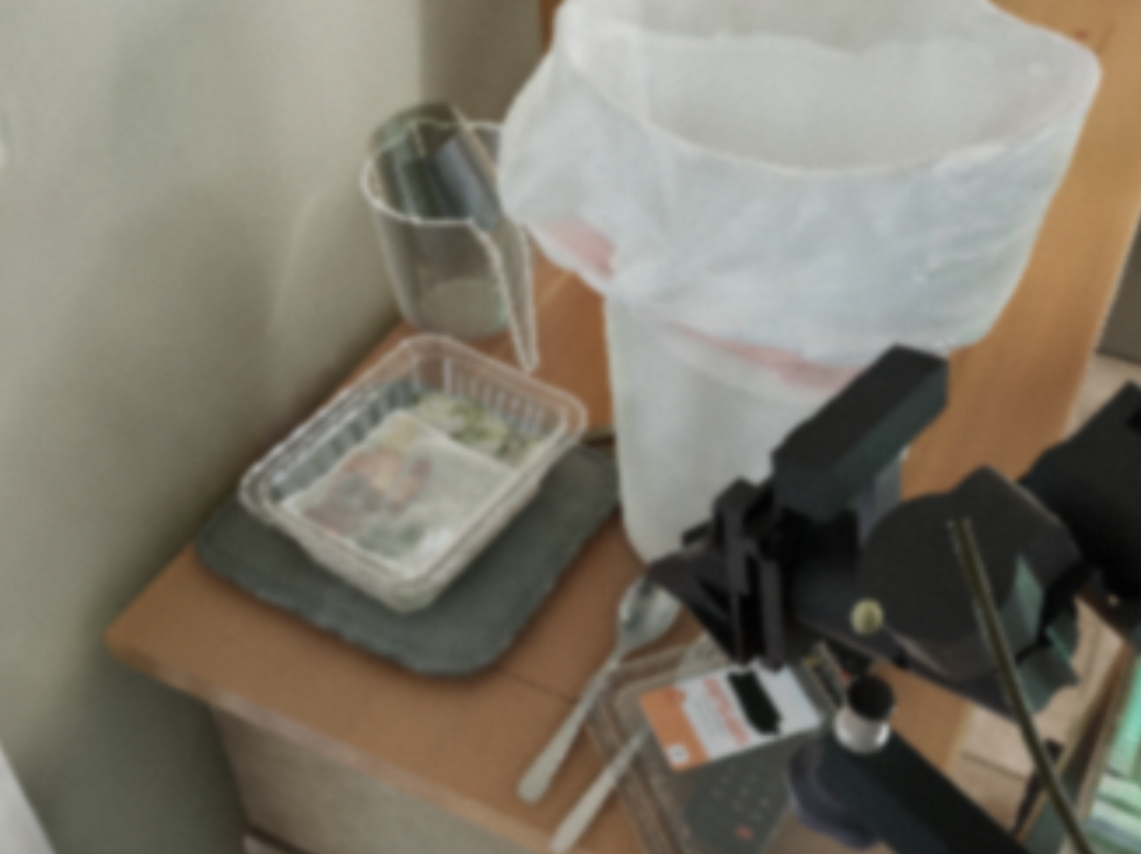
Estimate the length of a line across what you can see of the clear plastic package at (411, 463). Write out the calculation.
Physical size ≈ 17.6 cm
Edges: (316, 563), (507, 364)
Size in pixels = √((507 - 316)² + (563 - 364)²) = 276 px
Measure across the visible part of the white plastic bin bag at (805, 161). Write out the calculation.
Physical size ≈ 24.1 cm
Edges: (553, 43), (1025, 264)
Size in pixels = √((1025 - 553)² + (264 - 43)²) = 521 px
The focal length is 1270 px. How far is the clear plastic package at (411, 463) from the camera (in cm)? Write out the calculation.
Distance from the camera = focal length · physical size / size in pixels = 1270 · 17.6 / 276 = 81.0 cm
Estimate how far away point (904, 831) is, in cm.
37.5
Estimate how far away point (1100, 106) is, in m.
1.204
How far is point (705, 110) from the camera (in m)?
0.709
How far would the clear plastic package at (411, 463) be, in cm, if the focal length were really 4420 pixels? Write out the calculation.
Distance from the camera = focal length · physical size / size in pixels = 4420 · 17.6 / 276 = 281.9 cm
